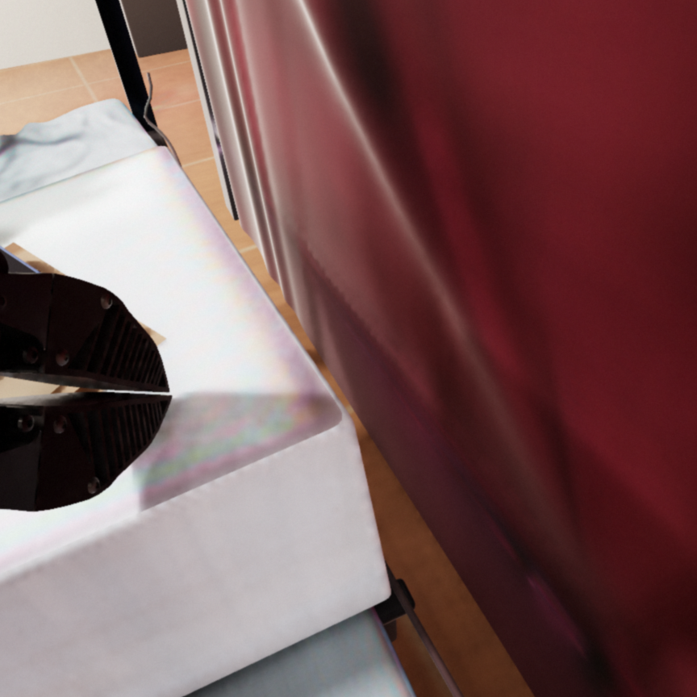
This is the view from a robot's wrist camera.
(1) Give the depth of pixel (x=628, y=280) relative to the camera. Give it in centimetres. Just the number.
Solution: 32.7
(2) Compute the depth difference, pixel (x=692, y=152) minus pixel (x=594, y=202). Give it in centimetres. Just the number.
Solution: -6.9
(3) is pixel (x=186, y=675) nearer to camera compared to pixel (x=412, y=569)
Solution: Yes.
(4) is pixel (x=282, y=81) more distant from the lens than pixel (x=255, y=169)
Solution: No.
